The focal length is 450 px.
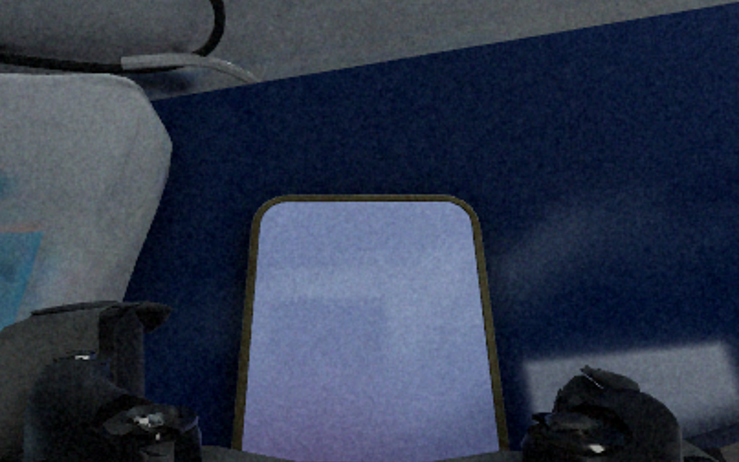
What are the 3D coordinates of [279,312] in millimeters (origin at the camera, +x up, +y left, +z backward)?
(-26, 28, -132)

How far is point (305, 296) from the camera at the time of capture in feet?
0.442

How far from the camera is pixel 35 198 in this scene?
0.124 meters

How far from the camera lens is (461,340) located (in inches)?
5.17

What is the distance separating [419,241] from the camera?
14.5 cm

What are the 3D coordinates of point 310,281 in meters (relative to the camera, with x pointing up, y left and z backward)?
(-0.017, 0.019, -0.137)

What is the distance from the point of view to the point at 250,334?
0.421 feet

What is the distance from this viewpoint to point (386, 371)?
0.414ft

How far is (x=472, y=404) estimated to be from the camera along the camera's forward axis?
123 millimetres

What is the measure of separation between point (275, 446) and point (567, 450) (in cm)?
9.4

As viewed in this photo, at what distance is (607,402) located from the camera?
0.050 metres

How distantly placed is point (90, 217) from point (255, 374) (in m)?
0.065

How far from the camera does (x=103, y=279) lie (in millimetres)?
127

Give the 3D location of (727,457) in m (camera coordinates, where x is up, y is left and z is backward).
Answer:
(-0.054, -0.083, -0.107)
